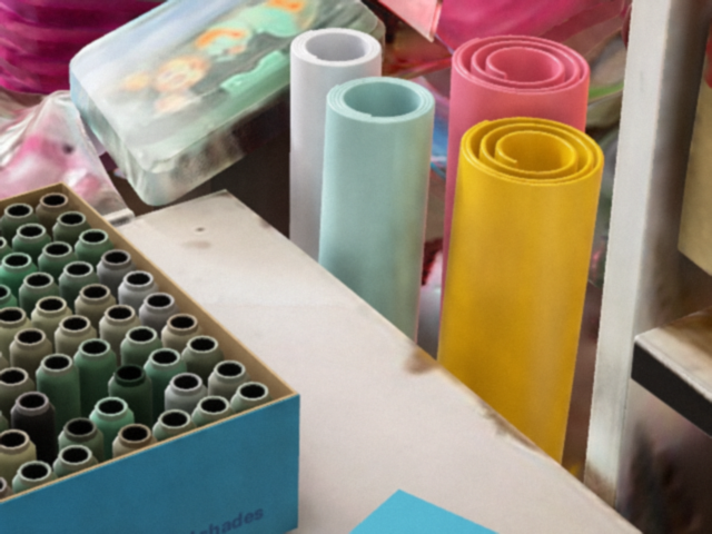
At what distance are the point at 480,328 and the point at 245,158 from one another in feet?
0.62

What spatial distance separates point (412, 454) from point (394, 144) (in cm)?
16.1

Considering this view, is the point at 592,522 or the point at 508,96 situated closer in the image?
the point at 592,522

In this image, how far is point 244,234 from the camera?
1.07 metres

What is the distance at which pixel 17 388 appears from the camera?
0.86 m

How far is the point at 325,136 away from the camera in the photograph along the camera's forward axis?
3.416ft

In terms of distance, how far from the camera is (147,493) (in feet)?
2.73

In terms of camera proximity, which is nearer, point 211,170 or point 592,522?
point 592,522

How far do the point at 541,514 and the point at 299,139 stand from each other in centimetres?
26.8

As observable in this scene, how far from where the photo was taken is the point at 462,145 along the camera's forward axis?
1.01 m

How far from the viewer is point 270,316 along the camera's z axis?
101.2 cm

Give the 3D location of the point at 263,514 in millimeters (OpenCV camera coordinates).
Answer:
(-35, 94, 872)

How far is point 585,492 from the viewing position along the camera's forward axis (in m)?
0.91

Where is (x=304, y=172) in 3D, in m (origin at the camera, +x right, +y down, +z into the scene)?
(-0.025, -0.045, 1.097)

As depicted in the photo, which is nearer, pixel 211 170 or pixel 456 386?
pixel 456 386

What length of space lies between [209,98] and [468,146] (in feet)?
0.53

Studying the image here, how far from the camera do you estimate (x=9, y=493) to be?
80.5 centimetres
